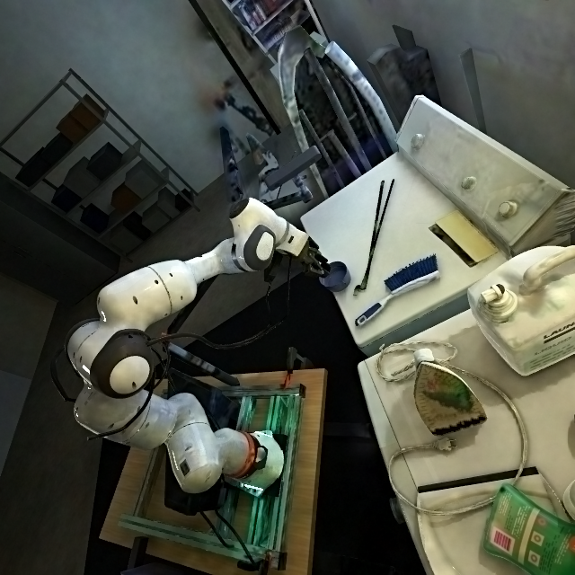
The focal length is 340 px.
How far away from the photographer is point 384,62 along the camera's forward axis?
65.26 inches

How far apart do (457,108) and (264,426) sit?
1761 mm

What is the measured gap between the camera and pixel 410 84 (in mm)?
1757

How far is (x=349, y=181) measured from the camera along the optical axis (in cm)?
191.1

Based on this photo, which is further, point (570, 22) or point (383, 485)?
point (383, 485)

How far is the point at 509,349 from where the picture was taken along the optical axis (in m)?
0.627

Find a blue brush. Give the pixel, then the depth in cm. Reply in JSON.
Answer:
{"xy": [418, 276], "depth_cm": 105.7}

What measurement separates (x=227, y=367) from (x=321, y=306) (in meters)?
0.873

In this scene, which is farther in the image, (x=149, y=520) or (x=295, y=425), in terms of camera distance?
(x=149, y=520)

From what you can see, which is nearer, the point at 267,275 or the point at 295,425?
the point at 267,275

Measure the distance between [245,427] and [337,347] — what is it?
3.690ft

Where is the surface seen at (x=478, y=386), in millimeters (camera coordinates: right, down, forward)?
(426, 222, 767)

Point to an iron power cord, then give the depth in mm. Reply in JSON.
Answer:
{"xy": [446, 446], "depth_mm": 720}

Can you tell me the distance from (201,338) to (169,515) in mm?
870

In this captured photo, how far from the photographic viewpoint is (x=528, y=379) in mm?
724

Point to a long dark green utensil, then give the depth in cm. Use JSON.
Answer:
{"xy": [367, 275], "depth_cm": 118.1}

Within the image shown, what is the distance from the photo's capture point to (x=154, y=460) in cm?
134.1

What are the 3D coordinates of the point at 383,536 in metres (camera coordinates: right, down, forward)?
(0.439, 1.143, 1.575)

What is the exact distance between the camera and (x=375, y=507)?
1650 millimetres

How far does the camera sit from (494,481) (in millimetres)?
661
